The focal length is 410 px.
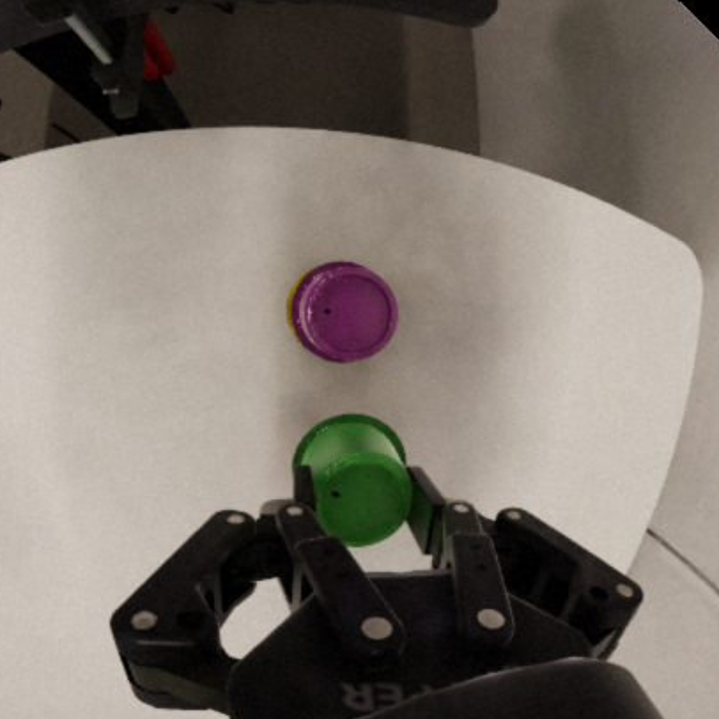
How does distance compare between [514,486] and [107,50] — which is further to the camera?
[514,486]

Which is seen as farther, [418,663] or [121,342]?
[121,342]

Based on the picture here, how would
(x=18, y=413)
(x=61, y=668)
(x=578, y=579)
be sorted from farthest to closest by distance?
(x=61, y=668)
(x=18, y=413)
(x=578, y=579)

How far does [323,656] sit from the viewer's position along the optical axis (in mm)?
63

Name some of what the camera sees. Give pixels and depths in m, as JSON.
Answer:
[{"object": "purple stacking cup", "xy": [358, 316], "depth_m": 0.205}]

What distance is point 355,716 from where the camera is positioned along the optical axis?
4.9 cm

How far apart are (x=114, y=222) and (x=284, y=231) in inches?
4.75

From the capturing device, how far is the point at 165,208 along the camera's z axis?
0.246 metres

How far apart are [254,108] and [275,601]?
939mm

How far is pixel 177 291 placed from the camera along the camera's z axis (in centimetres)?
25.6

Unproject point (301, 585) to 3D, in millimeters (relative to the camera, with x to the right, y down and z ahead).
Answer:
(-13, 57, 91)

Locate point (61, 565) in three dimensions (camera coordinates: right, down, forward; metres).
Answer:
(-0.271, 0.181, 0.263)

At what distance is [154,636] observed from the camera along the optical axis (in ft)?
0.189

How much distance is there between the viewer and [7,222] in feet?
0.721

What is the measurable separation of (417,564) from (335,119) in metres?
0.889

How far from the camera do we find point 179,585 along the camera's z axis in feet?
0.243

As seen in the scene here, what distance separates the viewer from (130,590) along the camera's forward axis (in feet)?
0.916

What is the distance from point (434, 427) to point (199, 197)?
0.237 metres
